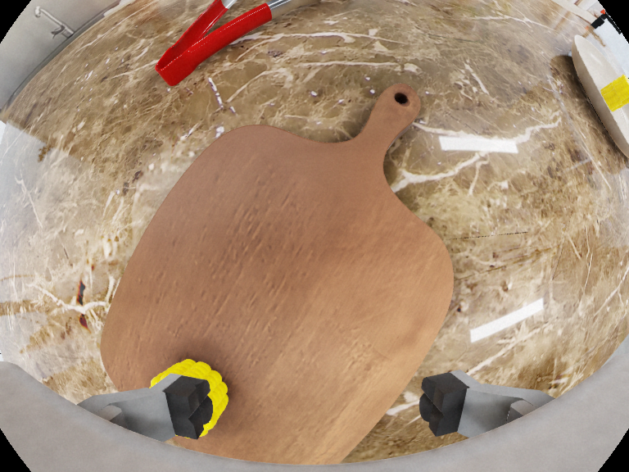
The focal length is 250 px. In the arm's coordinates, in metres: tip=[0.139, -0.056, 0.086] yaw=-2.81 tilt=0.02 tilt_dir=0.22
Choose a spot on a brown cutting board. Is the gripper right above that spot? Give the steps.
Brown cutting board: at (346, 271)
Spot straight below the gripper: (317, 344)
Error right in the picture: about 0.018 m
Error up in the picture: about 0.045 m
Picture right, in the arm's axes = (cos(yaw), sin(yaw)) = (cos(-2.81), sin(-2.81)) = (-0.946, -0.326)
Picture up, in the arm's axes = (-sin(yaw), cos(yaw)) = (0.326, -0.946)
Move = error right * picture right + error up * picture up = 0.018 * (-0.946, -0.326) + 0.045 * (0.326, -0.946) = (-0.002, -0.048) m
Target = tip + move = (0.139, -0.056) + (-0.002, -0.048) = (0.137, -0.104) m
Distance to move = sqrt((-0.002)^2 + (-0.048)^2) = 0.048 m
Lined up (within 0.02 m)? 0.048 >= 0.02, so no
